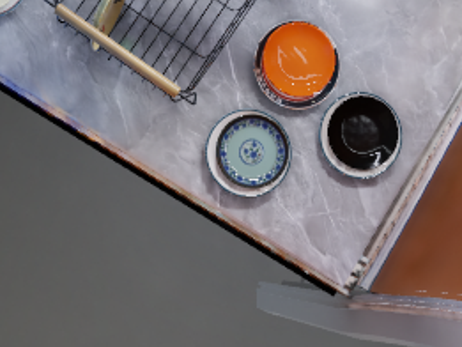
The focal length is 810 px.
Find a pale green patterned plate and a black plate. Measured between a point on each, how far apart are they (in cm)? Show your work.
Pale green patterned plate: pixel (239, 144), depth ≈ 165.0 cm
Black plate: pixel (349, 131), depth ≈ 167.9 cm
Difference across the image ≈ 23.2 cm
Depth difference = 167.9 - 165.0 = 2.9 cm
Straight-line distance = √(difference across the image² + depth difference²) = √(23.2² + 2.9²) = 23.4 cm
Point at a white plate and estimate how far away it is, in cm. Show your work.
Location: (209, 161)
Edges: (248, 108), (248, 197)
Apparent size = 197 - 108 = 89 px
Actual size ≈ 18.1 cm
Depth = focal length × actual size / apparent size = 810 × 18.1 / 89 = 164.7 cm
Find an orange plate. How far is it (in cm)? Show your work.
Location: (308, 62)
Edges: (298, 23), (298, 97)
Apparent size = 97 - 23 = 74 px
Actual size ≈ 15.1 cm
Depth = focal length × actual size / apparent size = 810 × 15.1 / 74 = 165.3 cm
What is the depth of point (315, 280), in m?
1.760
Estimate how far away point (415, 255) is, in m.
1.615
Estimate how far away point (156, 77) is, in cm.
143.4
